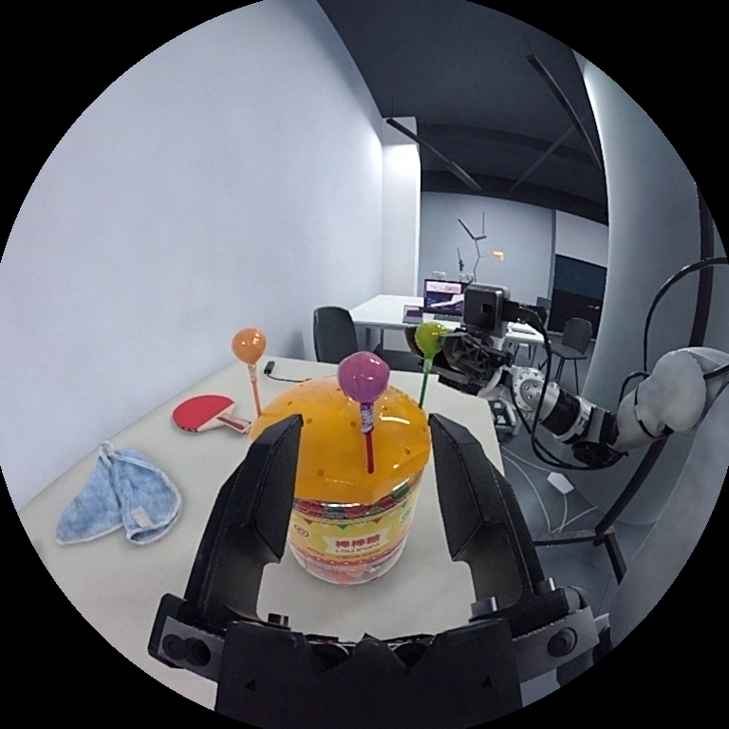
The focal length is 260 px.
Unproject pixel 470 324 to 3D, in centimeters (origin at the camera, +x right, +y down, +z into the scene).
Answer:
(11.4, -4.4, 26.3)

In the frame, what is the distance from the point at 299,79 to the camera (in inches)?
29.49

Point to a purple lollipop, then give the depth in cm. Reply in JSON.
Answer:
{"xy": [358, 384], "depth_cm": 12.0}

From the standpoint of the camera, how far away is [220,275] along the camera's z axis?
747mm

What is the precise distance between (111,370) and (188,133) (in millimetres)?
701

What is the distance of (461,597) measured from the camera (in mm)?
196

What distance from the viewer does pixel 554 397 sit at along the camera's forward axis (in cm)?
26.5

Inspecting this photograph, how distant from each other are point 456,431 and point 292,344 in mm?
1292

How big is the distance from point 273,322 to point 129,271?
708 millimetres

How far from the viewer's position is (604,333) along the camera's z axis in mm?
1063

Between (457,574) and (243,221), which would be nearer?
(457,574)

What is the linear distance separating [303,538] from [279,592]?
12.5cm

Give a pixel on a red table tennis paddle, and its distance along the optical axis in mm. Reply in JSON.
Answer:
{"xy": [204, 412], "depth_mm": 521}

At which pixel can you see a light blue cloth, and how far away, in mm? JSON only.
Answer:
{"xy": [115, 476], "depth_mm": 260}

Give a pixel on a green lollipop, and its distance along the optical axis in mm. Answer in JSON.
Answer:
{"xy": [429, 335], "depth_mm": 188}

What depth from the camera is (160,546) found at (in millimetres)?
216

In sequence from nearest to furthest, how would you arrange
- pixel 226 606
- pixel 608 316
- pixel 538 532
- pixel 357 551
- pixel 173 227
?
1. pixel 226 606
2. pixel 357 551
3. pixel 173 227
4. pixel 538 532
5. pixel 608 316

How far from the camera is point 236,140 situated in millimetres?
611

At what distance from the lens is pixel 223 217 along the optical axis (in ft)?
2.265

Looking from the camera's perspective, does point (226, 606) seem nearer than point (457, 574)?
Yes

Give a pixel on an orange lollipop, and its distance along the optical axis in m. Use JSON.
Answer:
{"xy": [250, 352], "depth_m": 0.175}

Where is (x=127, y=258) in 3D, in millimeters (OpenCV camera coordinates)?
(-570, -255, 405)
